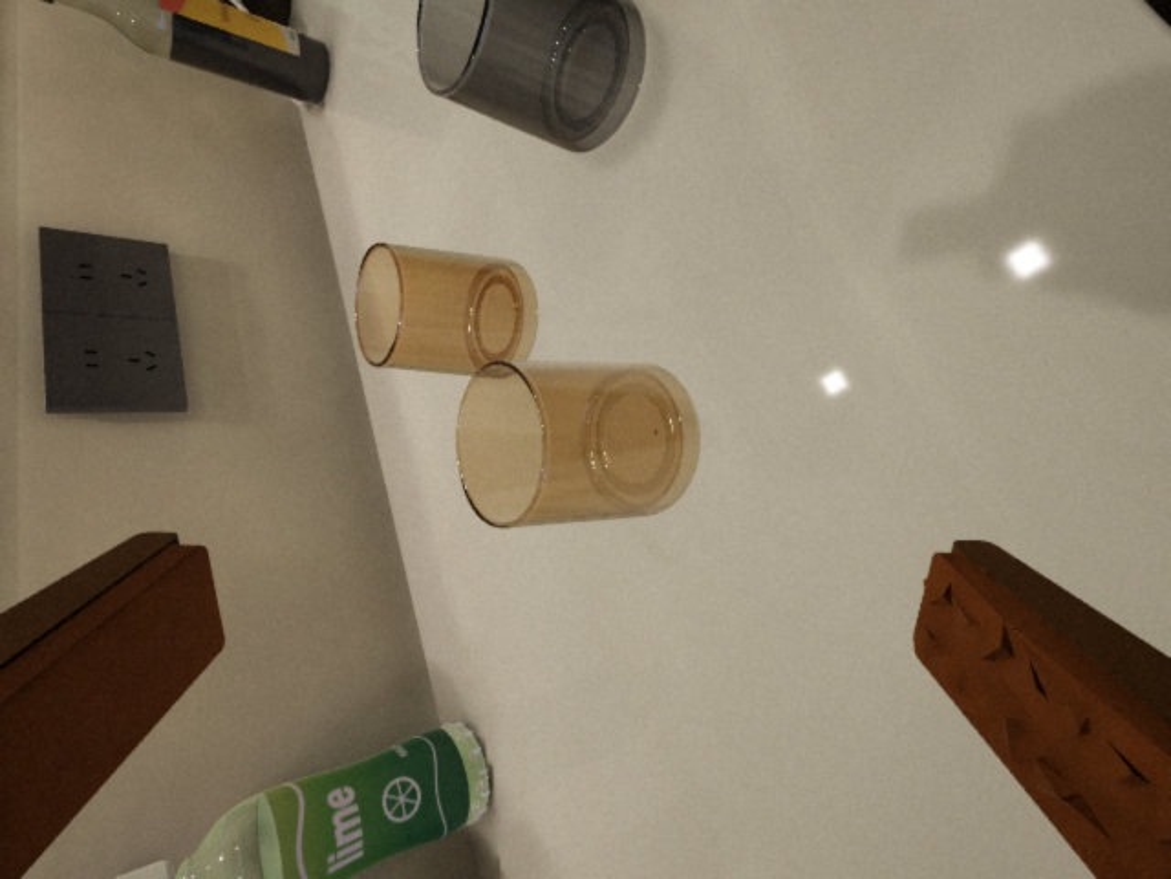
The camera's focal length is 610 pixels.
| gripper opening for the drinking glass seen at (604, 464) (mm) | 69 |
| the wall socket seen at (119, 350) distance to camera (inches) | 19.3 |
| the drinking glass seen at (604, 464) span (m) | 0.112 |
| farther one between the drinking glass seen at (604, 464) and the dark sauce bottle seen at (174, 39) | dark sauce bottle |
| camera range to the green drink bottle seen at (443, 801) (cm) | 41.7 |
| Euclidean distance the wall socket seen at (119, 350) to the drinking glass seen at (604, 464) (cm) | 46.3 |
